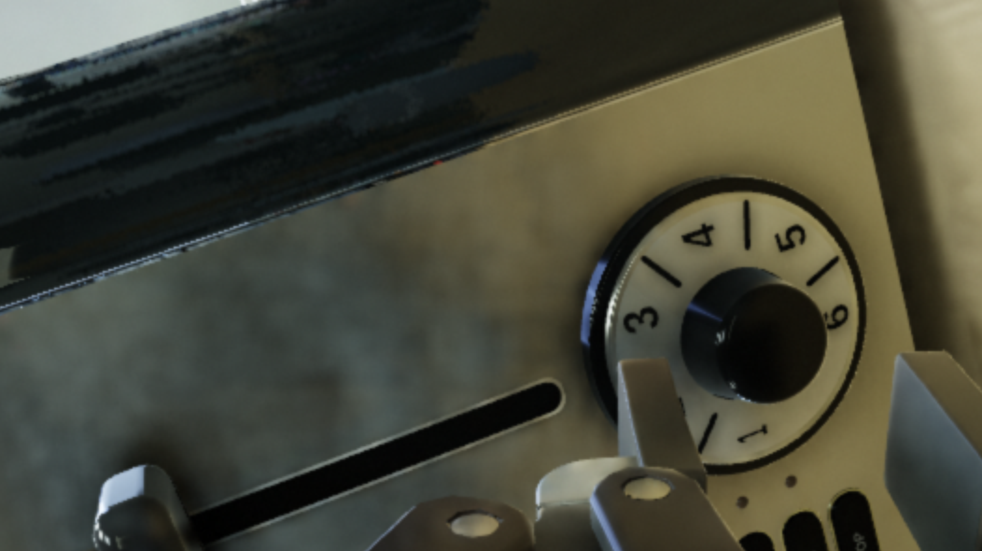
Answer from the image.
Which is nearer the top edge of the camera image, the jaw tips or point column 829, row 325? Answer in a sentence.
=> Point column 829, row 325 is closer to the top edge than the jaw tips.
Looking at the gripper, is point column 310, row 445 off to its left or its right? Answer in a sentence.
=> In this image, point column 310, row 445 sits on the gripper's left.
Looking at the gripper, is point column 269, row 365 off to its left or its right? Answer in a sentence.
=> In this image, point column 269, row 365 sits on the gripper's left.
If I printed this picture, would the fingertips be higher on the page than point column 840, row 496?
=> Yes.
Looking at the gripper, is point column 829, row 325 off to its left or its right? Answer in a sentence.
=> In this image, point column 829, row 325 sits on the gripper's right.
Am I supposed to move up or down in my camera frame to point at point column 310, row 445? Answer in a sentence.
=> In the camera picture, the jaws need to travel toward point column 310, row 445 by going down.
